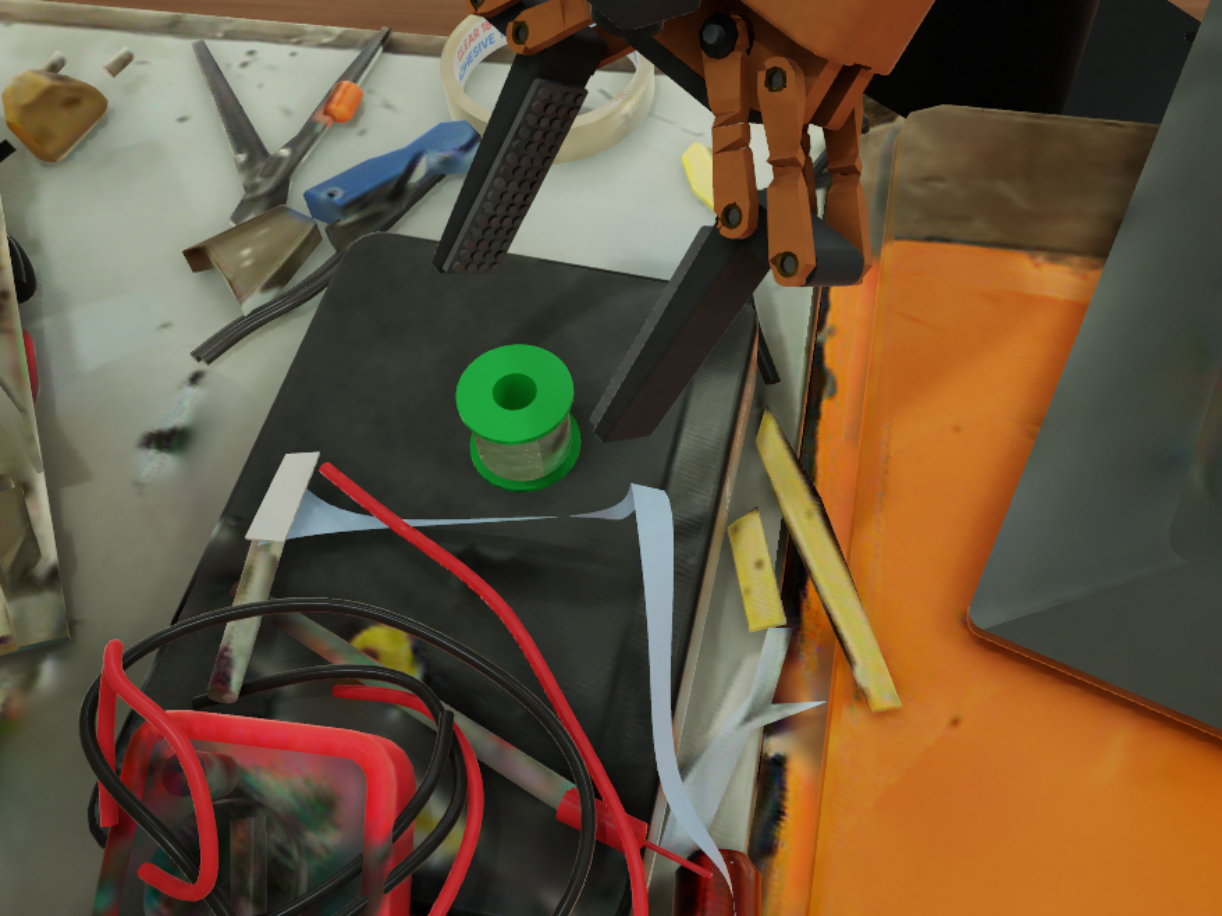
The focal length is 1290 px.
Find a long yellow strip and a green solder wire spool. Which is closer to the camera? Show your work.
Long yellow strip: pixel (796, 496), depth ≈ 42.8 cm
Green solder wire spool: pixel (521, 390), depth ≈ 38.5 cm
Compare the depths: 38.5 < 42.8
Answer: green solder wire spool
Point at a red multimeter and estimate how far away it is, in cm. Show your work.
Position in the image: (262, 855)
Endpoints: (100, 817), (592, 851)
Apparent size = √((592 − 100)² + (851 − 817)²) = 493 px
Real size ≈ 11.5 cm
Depth = focal length × real size / apparent size = 1290 × 11.5 / 493 = 30.1 cm
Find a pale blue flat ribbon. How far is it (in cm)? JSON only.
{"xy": [657, 525], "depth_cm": 32.0}
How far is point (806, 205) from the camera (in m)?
0.293
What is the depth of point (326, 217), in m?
0.492
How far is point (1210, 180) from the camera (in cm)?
47.2
